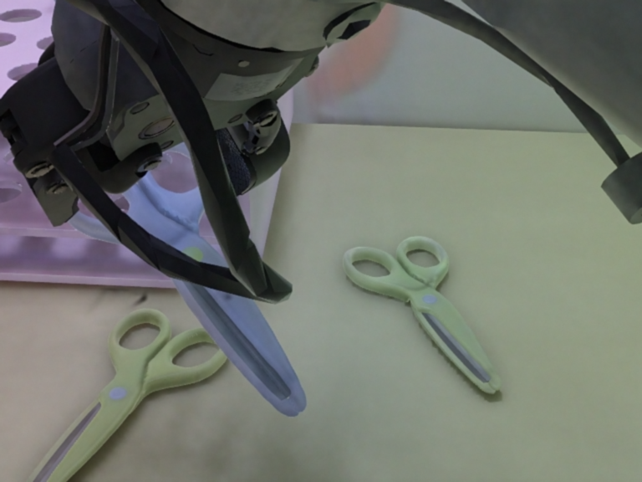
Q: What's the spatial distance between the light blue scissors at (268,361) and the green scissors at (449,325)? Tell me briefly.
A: It comes to 17.0 cm.
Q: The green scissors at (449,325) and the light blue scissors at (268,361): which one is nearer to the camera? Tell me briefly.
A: It looks like the light blue scissors is nearer.
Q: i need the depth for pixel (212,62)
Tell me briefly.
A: About 19.3 cm from the camera.
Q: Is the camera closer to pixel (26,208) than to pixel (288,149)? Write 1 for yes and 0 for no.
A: 0
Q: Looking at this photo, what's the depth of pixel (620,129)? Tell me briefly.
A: Roughly 8.1 cm from the viewpoint.
